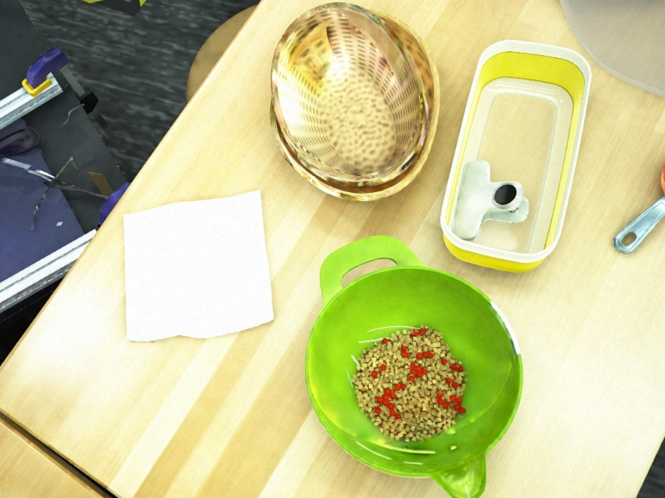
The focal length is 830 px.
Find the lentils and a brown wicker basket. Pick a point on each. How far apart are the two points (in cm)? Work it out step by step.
Lentils: pixel (396, 387), depth ≈ 78.6 cm
Brown wicker basket: pixel (336, 131), depth ≈ 91.0 cm
Gap in the image plane ≈ 26.1 cm
Depth gap = 91.0 - 78.6 = 12.4 cm
Distance = √(gap in the image plane² + depth gap²) = √(26.1² + 12.4²) = 28.9 cm
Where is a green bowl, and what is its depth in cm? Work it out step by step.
Pixel: (496, 406)
Edges: (313, 324), (517, 408)
Size in pixels = √((517 - 313)² + (408 - 324)²) = 221 px
Actual size ≈ 19.1 cm
Depth = focal length × actual size / size in pixels = 830 × 19.1 / 221 = 71.7 cm
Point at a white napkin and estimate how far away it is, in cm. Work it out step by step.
Pixel: (183, 245)
Edges: (125, 275), (267, 260)
Size in pixels = √((267 - 125)² + (275 - 260)²) = 143 px
Actual size ≈ 15.6 cm
Depth = focal length × actual size / size in pixels = 830 × 15.6 / 143 = 90.5 cm
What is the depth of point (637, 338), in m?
0.785
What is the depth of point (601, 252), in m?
0.823
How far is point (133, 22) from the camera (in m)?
2.286
